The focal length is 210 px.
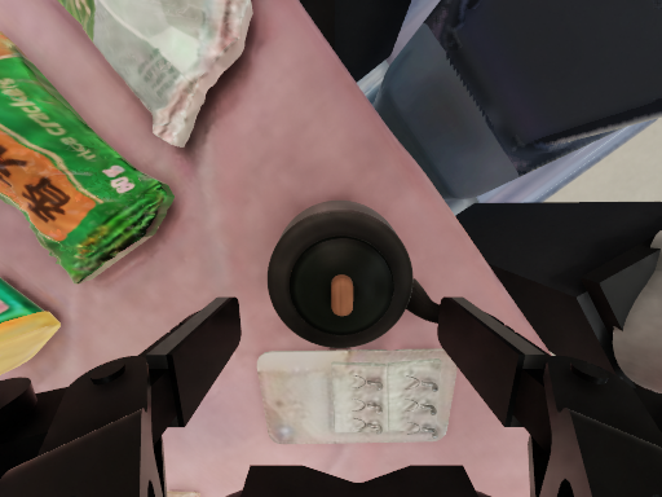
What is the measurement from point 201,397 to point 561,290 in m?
0.28

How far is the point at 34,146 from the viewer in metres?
0.13

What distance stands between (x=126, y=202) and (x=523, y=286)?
0.39 m

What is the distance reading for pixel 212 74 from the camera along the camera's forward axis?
0.462ft

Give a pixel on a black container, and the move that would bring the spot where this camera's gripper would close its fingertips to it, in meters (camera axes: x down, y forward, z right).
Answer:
(415, 298), offset (0.003, 0.039, 0.050)

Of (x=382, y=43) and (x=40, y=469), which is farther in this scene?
(x=382, y=43)

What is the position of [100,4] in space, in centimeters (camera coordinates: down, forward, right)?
(-14.2, 12.3, -13.4)

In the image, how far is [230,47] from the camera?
13.3 cm

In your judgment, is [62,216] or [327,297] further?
[62,216]

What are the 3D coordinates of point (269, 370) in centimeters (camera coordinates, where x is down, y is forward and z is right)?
(11.3, 19.7, -5.7)

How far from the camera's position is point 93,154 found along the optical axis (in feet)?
0.49

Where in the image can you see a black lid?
[322, 275]

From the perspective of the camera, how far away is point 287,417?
0.21 meters

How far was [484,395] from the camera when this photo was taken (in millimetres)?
64

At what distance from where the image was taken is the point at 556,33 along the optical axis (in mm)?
186

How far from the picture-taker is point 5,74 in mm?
135

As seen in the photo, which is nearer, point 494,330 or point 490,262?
point 494,330

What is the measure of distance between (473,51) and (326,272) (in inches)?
13.16

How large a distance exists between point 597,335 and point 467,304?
225 millimetres
